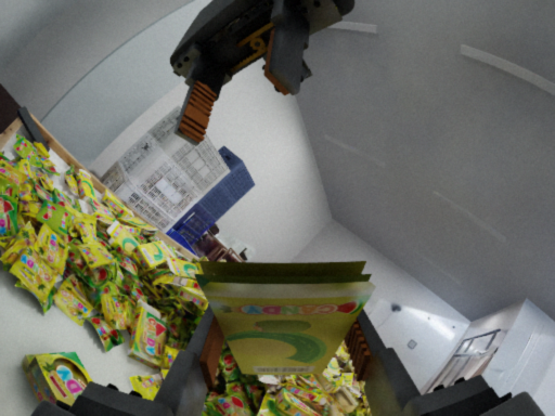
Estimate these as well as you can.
(1) Which is the far one, the white crate at (171, 184) or the green sachet at (107, 338)?
A. the white crate
B. the green sachet
Solution: A
(2) Say which is more distant from the camera: pixel (105, 245) or the green candy packet at (52, 212).
A. the green candy packet at (52, 212)
B. pixel (105, 245)
Solution: B
(3) I need to know which is nearer the camera, pixel (204, 189) or pixel (128, 192).
A. pixel (204, 189)
B. pixel (128, 192)
Solution: B
(4) Can you tell how much farther the camera is from pixel (149, 167) than from pixel (201, 384)?
A. 77.3 cm
B. 250.1 cm
C. 139.1 cm
Solution: C
(5) how far is the white crate at (171, 184) from the green sachet at (107, 338) in real life
A. 345.1 cm
B. 154.5 cm
C. 103.4 cm
D. 230.9 cm
Solution: B
(6) How far would I have to move to get from pixel (129, 157) to the green candy packet at (52, 212) in a straight line?
A. 73.0 cm
B. 144.4 cm
Solution: B
(7) Estimate the camera's range to pixel (129, 157).
A. 80.0 cm
B. 152.8 cm
Solution: B
(8) What's the depth to pixel (69, 399)?
A. 6.7 cm
B. 12.0 cm
Solution: B
